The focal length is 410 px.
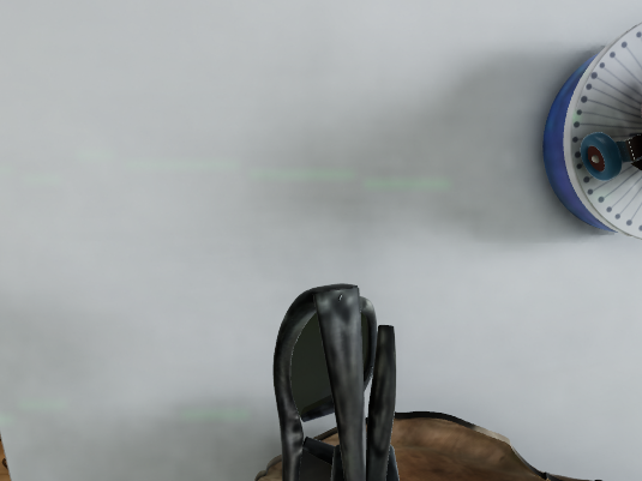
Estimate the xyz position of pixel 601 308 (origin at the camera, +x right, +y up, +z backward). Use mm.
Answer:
(159, -39, -219)

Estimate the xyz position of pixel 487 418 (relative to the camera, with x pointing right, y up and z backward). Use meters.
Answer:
(0.099, -0.105, -0.234)

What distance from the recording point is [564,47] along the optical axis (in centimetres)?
20.0

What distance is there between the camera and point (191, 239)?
0.754ft

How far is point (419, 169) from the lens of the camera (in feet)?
0.70

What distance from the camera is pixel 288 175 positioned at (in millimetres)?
220

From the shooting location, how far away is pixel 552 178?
20.4 centimetres

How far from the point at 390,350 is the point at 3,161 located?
227 mm

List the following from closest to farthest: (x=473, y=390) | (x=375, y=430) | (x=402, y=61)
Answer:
(x=375, y=430) → (x=402, y=61) → (x=473, y=390)

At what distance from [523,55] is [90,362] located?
287 millimetres

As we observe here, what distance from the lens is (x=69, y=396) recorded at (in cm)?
25.0

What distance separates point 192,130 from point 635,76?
209mm

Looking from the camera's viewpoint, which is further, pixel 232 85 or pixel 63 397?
pixel 63 397

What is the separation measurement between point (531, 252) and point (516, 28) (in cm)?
11.5

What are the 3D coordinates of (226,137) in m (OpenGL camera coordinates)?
(-0.048, 0.053, -0.220)

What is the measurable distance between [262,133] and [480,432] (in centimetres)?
18.1

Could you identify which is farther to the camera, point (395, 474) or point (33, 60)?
point (33, 60)

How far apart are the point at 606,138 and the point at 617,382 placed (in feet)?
0.50

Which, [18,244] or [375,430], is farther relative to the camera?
[18,244]

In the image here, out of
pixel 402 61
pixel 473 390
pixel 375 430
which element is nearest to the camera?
pixel 375 430

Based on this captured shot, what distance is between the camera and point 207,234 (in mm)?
229

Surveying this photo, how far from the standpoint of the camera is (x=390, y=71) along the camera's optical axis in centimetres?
20.8

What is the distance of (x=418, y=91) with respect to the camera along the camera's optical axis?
0.21m
